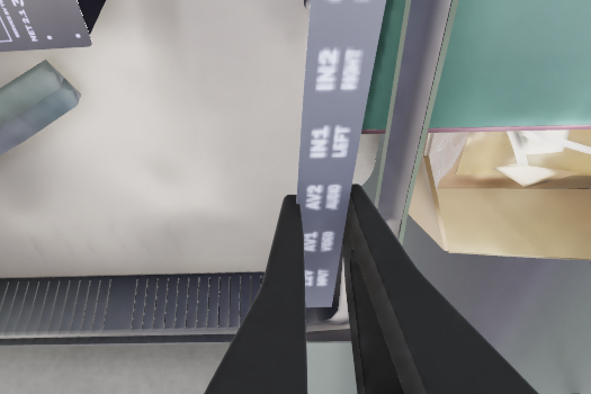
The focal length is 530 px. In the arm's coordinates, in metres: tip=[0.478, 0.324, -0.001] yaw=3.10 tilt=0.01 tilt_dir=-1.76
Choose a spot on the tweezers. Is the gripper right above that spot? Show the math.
Tweezers: pixel (2, 128)
Going straight down, the gripper lands at: (305, 50)
Error right in the image ≈ -0.107 m
Error up in the image ≈ -0.026 m
Image right, in the arm's axes = (cos(yaw), sin(yaw)) = (cos(3.10), sin(3.10)) = (-0.999, 0.042)
Image up, in the arm's axes = (-sin(yaw), cos(yaw)) = (-0.042, -0.999)
Move = error right × image right + error up × image up = -0.107 × (-0.999, 0.042) + (-0.026) × (-0.042, -0.999) = (0.108, 0.021) m
New position = tip + move = (0.478, 0.324) + (0.108, 0.021) = (0.586, 0.345) m
Length of the move = √(0.108² + 0.021²) = 0.110 m
Lined up (within 0.02 m)? 0.110 ≥ 0.02, so no
